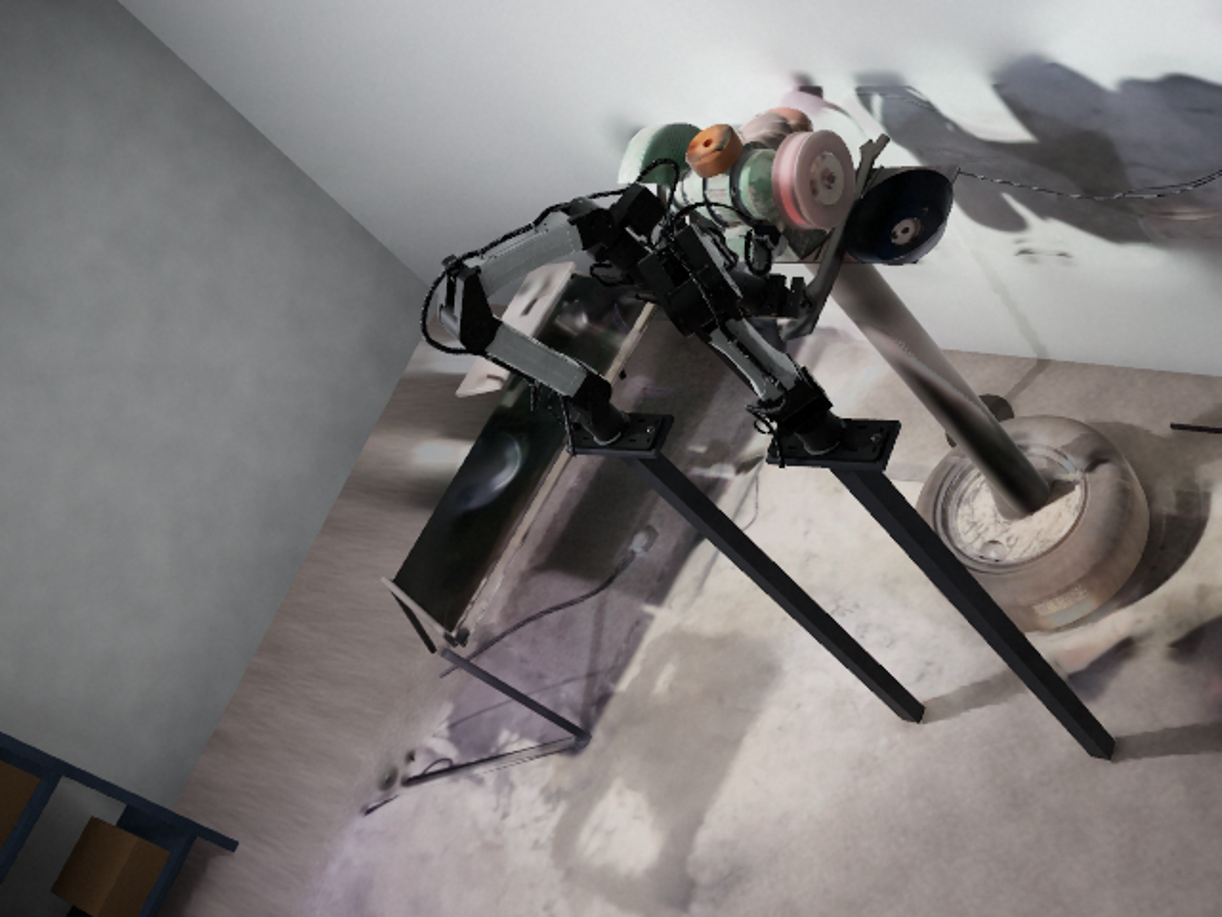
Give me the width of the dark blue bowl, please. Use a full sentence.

The width across the dark blue bowl works out to 0.19 metres.

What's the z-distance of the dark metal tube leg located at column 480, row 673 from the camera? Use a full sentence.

The distance between the camera and the dark metal tube leg located at column 480, row 673 comes out to 3.43 metres.

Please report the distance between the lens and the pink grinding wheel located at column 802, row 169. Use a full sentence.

Measured from the camera, the pink grinding wheel located at column 802, row 169 is 2.15 metres away.

